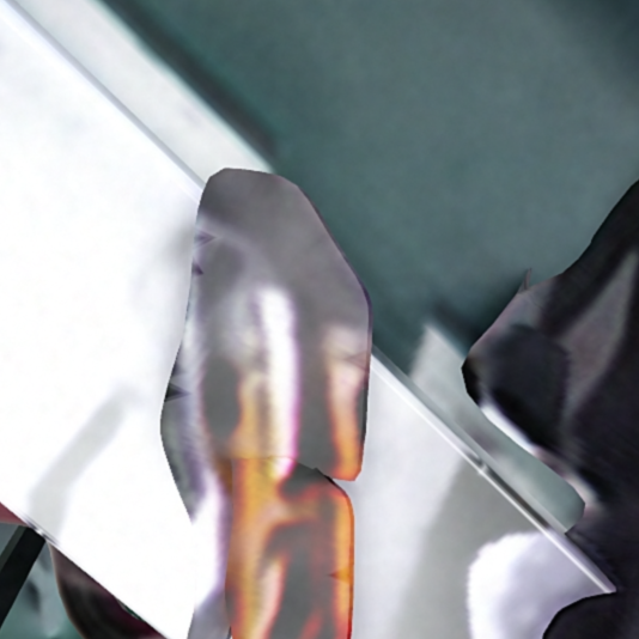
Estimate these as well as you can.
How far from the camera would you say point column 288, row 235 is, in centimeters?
13.0 centimeters
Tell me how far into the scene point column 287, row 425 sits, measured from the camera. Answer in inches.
5.6 inches
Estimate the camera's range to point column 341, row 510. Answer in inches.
5.7 inches
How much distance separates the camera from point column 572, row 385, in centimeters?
16.7 centimeters
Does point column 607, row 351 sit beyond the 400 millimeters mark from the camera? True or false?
False
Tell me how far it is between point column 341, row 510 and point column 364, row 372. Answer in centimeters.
2.5 centimeters
